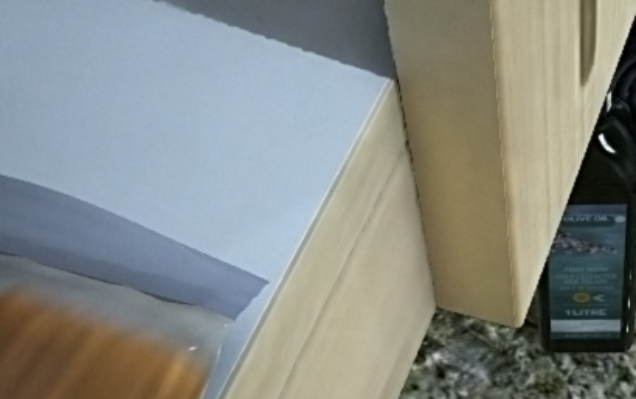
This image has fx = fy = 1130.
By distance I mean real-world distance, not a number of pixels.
Length of the straight line joining pixel 383,176 and pixel 585,111?
=> About 7.0 centimetres.
In this picture, how far from the camera is pixel 100,334?
=> It's about 13.2 centimetres away.
Pixel 585,111 or pixel 155,30, farther from camera?
=> Pixel 585,111 is more distant.
From the camera's point of view, is pixel 548,135 or pixel 470,365 farther away?
=> Pixel 470,365.
Give me the depth of pixel 383,176.
=> It's 18.1 centimetres away.
Can you tell how far pixel 273,351 is from the camera?
=> It's 15.7 centimetres away.
